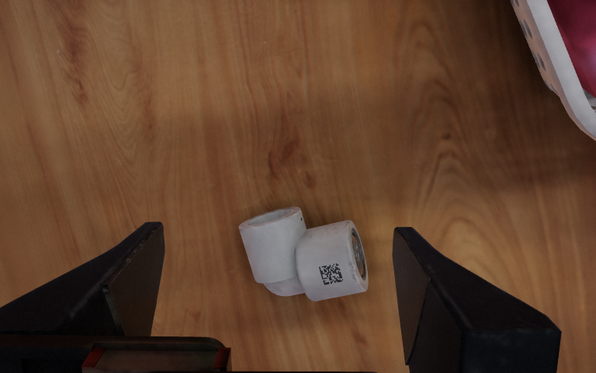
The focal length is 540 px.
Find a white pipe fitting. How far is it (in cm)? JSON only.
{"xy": [281, 256], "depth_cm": 27.1}
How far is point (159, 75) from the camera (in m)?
0.296
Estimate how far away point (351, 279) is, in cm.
26.4
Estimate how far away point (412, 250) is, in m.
0.177
